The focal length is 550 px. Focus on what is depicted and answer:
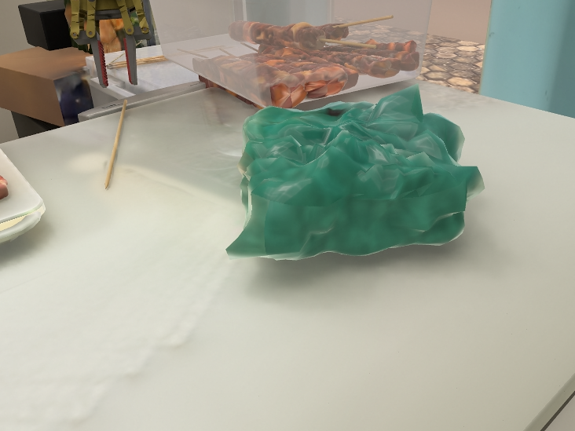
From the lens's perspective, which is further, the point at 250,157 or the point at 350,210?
the point at 250,157

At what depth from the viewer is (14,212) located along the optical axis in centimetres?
47.3

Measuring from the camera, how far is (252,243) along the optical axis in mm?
396

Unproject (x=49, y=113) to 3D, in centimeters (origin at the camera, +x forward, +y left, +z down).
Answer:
(147.3, 63.4, -27.3)

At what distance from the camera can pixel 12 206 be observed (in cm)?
48.3

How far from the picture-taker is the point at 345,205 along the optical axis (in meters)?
0.412

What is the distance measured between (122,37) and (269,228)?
1376mm

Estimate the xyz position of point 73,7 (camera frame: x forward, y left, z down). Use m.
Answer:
(0.703, 0.273, -0.265)

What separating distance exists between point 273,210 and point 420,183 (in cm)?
11.6

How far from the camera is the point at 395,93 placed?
497 millimetres

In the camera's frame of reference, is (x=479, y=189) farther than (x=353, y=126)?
No

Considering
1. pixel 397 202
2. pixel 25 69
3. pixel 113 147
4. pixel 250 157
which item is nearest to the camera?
pixel 397 202

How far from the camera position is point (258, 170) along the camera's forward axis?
1.442 feet

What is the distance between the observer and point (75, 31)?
27.72 inches

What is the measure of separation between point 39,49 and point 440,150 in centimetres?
157.8

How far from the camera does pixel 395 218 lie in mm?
424

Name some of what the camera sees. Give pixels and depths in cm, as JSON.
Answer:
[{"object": "green bag", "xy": [372, 206], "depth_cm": 41.9}, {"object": "bare bamboo skewer", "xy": [107, 183], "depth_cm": 56.6}, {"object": "tray", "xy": [9, 235], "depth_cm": 45.0}]

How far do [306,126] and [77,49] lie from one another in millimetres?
1409
